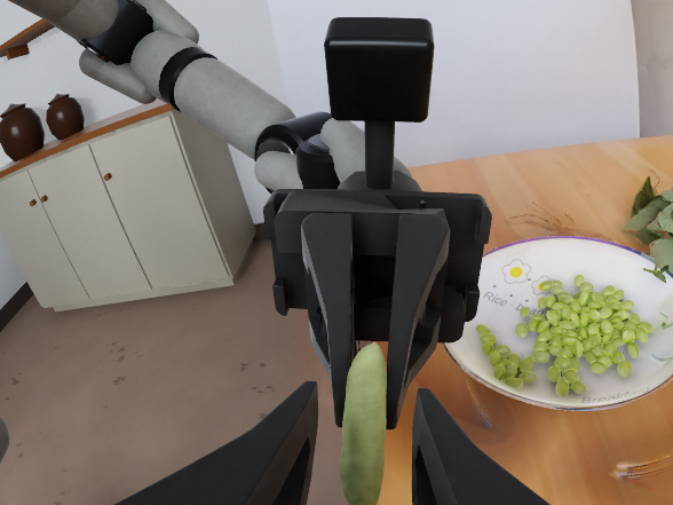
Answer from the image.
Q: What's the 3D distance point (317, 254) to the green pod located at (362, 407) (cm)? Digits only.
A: 6.1
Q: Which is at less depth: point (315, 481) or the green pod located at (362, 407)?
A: green pod located at (362, 407)
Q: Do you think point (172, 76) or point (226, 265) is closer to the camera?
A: point (172, 76)
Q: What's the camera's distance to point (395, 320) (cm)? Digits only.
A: 14.4
